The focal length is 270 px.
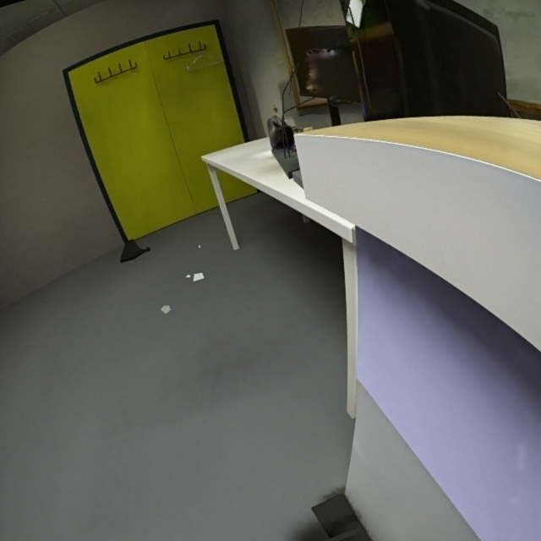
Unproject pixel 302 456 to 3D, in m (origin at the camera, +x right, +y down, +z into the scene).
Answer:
(0.105, 0.616, 0.729)

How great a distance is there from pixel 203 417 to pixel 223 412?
0.285 feet

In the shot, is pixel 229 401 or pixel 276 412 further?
pixel 229 401

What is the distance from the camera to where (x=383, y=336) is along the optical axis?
119 millimetres

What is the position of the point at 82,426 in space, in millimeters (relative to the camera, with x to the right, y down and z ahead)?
(-914, 758, 913)

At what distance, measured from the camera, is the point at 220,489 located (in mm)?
669

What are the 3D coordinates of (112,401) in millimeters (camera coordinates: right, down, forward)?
(-769, 637, 1036)

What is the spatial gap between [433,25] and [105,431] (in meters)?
1.66

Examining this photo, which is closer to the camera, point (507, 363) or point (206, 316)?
point (507, 363)

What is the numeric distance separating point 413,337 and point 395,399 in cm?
5.5

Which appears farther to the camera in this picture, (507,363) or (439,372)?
(439,372)

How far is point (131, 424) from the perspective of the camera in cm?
91.9

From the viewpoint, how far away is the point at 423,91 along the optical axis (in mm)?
322

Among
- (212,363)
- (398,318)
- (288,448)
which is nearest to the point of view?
(398,318)

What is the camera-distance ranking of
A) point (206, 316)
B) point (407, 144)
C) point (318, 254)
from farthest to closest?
point (318, 254) → point (206, 316) → point (407, 144)

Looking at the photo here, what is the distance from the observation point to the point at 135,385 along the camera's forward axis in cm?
110.3

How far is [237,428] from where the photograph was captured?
0.86 meters

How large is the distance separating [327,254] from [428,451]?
64.25 inches

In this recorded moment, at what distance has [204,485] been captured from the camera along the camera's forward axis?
0.68 metres

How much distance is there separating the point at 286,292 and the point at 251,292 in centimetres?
21.1

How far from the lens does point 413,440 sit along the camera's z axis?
0.11 m

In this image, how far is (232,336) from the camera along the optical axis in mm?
1272
